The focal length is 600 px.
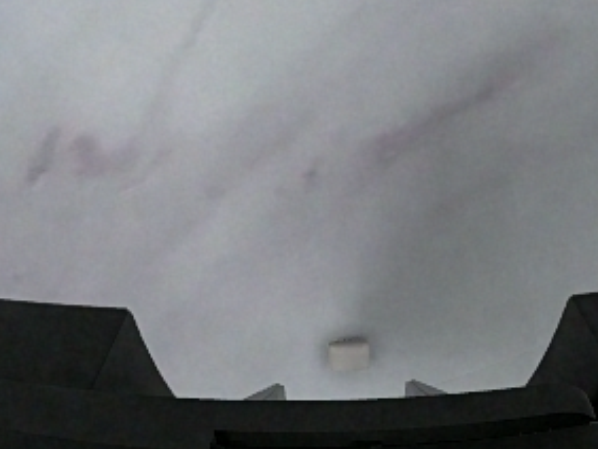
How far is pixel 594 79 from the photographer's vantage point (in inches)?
6.68

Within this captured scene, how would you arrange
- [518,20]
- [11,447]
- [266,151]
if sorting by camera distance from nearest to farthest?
1. [11,447]
2. [518,20]
3. [266,151]

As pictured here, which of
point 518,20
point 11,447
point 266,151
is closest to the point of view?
point 11,447

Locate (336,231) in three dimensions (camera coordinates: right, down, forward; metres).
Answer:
(0.012, 0.002, 0.196)

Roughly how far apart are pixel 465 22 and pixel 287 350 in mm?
129

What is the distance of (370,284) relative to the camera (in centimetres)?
20.3

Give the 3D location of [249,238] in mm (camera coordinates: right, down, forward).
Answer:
(-16, 5, 198)

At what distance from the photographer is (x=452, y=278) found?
7.92 inches

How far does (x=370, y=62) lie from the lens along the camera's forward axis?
0.564ft

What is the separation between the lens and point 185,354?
221 millimetres

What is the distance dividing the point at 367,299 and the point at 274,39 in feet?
0.307

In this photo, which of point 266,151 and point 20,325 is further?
point 266,151

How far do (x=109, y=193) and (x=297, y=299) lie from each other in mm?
74

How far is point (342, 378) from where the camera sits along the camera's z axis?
0.221 metres

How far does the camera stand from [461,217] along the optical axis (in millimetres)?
191

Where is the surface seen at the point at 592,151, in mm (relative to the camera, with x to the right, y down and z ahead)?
(97, -21, 180)

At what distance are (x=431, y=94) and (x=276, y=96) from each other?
4.7cm

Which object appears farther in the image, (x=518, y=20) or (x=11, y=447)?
(x=518, y=20)

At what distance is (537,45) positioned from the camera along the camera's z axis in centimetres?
16.7

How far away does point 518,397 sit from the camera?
0.042m

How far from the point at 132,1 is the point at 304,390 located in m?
0.152

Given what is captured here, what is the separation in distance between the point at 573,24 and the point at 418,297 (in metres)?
0.105
